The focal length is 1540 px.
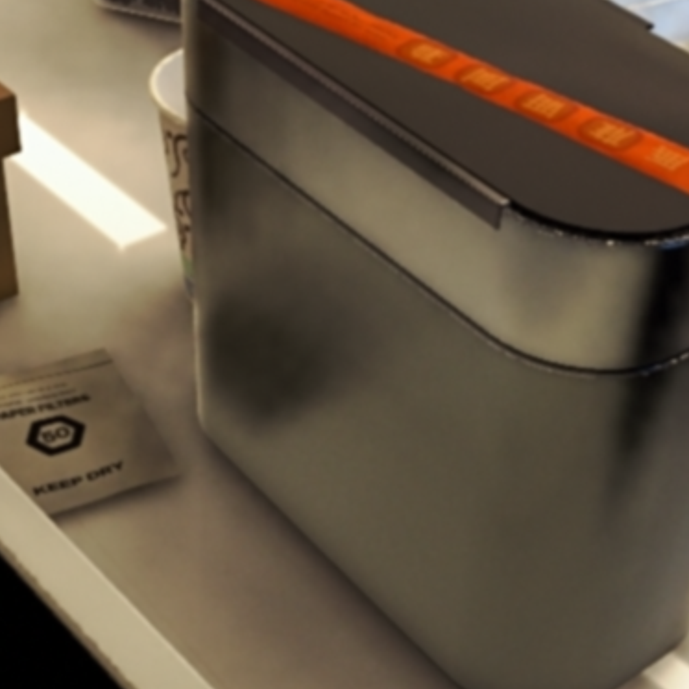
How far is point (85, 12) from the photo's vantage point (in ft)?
3.325

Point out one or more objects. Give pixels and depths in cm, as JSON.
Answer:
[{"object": "orange strip", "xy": [414, 52], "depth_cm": 52.1}, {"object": "steel bin", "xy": [362, 237], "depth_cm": 52.2}]

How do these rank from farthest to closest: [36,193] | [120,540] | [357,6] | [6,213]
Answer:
[36,193] > [6,213] > [120,540] > [357,6]

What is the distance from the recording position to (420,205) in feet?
1.593

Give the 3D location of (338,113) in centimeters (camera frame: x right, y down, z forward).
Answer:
(-0.2, -7.5, 50.2)

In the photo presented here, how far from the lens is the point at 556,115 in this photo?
19.32 inches

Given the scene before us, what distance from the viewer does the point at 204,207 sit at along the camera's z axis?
1.996 ft

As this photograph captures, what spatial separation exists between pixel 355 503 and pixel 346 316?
85 mm

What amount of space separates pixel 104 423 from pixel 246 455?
0.069m

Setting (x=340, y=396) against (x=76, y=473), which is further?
(x=76, y=473)

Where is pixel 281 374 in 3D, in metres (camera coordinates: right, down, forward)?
(-0.025, 0.012, 0.606)

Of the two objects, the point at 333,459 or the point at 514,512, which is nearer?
the point at 514,512

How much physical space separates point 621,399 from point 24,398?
31.6cm

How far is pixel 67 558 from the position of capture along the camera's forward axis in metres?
0.488

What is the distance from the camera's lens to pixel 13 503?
50.7 cm

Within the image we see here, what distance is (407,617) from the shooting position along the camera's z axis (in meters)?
0.595

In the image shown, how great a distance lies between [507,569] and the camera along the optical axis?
0.531m

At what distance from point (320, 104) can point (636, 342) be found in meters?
0.133
